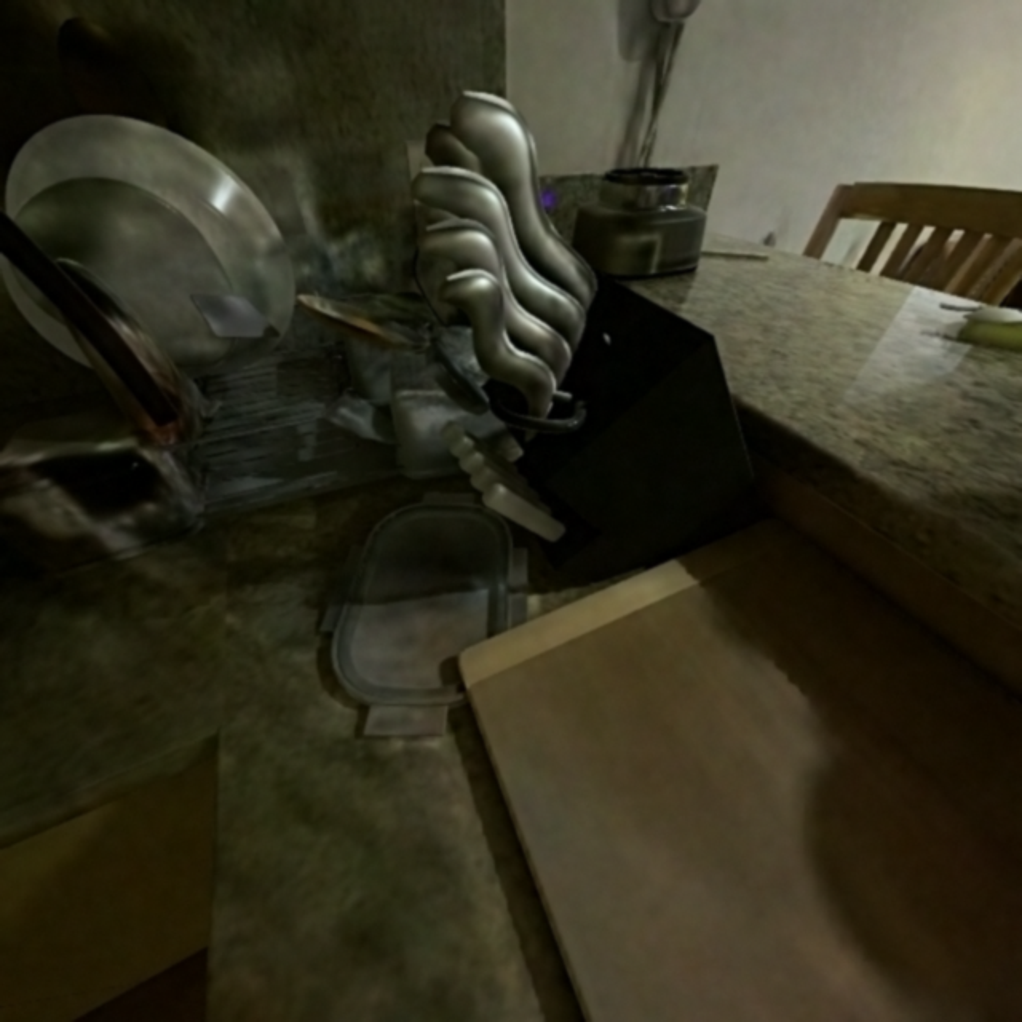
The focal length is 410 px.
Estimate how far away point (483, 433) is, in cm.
43.9
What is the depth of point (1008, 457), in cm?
30.5
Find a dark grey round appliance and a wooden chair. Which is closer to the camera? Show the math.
Dark grey round appliance: pixel (610, 238), depth ≈ 58.1 cm
Wooden chair: pixel (1006, 219), depth ≈ 74.9 cm
Compare the depths: 58.1 < 74.9
Answer: dark grey round appliance
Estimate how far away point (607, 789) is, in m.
0.238
